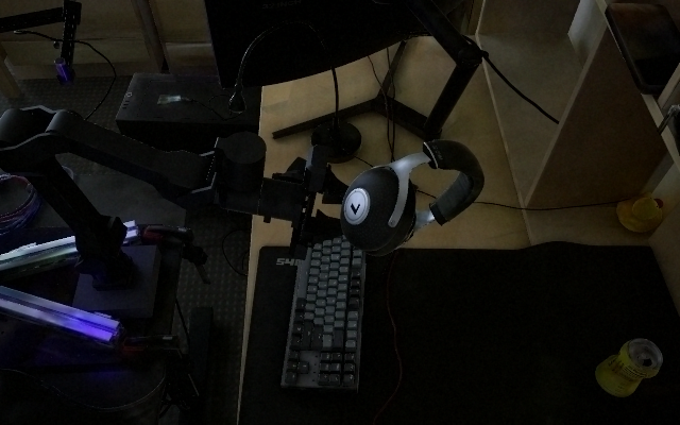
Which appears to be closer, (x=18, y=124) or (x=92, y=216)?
(x=18, y=124)

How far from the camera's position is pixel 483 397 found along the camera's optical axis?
98.4 centimetres

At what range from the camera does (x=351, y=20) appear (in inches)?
46.80

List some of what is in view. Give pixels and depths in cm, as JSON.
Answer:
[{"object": "headphones", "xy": [373, 196], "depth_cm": 66.9}, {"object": "black lamp", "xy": [353, 139], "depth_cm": 132.3}, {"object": "yellow can", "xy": [627, 379], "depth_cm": 92.7}]

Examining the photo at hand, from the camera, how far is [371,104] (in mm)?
1396

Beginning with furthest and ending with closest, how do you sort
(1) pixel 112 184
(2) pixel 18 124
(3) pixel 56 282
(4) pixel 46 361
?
(1) pixel 112 184 > (3) pixel 56 282 > (4) pixel 46 361 > (2) pixel 18 124

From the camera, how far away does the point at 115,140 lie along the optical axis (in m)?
0.781

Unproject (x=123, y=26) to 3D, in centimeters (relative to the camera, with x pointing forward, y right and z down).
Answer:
(241.2, -91.5, -78.9)

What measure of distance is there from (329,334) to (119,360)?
0.391 meters

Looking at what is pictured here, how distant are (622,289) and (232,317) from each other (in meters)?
1.238

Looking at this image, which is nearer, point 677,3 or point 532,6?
point 677,3

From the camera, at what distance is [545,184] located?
1147mm

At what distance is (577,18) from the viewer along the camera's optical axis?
5.143 ft

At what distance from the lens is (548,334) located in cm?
104.2

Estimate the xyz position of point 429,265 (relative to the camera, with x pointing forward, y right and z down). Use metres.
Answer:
(1.143, 0.180, 0.105)

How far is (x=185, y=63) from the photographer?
253.8 centimetres

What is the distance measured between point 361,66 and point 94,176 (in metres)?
0.723

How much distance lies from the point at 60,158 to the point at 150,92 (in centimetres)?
70.4
